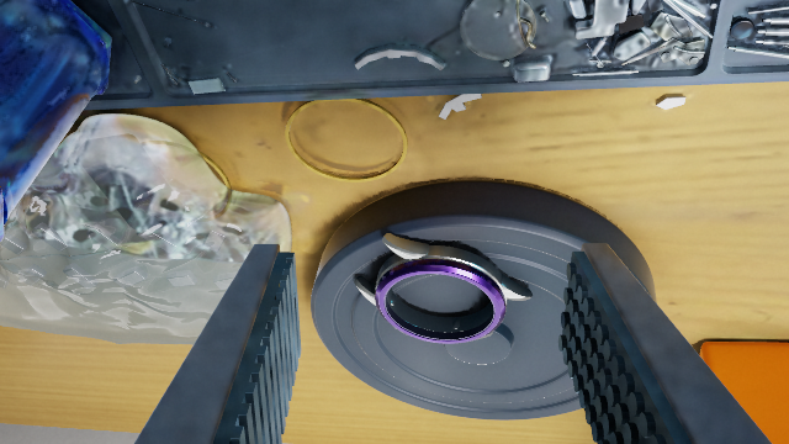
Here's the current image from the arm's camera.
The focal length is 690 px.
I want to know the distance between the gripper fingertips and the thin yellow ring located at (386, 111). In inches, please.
2.7
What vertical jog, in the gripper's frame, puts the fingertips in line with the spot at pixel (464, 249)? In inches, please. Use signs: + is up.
-0.8
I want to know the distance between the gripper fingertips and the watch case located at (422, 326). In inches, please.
3.4
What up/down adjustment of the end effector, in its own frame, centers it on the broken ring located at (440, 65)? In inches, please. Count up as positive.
1.3
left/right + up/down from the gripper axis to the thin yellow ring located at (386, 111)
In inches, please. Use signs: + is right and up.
(-0.4, 0.8)
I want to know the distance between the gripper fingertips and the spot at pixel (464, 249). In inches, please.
2.6
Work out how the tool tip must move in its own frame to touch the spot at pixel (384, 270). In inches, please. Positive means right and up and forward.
(-0.4, -1.0, 2.4)
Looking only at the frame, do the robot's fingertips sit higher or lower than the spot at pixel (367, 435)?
higher
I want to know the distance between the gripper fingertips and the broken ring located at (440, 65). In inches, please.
2.5
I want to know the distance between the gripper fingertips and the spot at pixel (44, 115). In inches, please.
3.8
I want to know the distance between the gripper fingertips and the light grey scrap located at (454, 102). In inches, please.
2.6
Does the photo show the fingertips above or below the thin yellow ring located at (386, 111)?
below
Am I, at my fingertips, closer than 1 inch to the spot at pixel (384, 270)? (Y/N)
N
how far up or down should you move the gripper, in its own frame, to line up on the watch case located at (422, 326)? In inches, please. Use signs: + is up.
-2.0
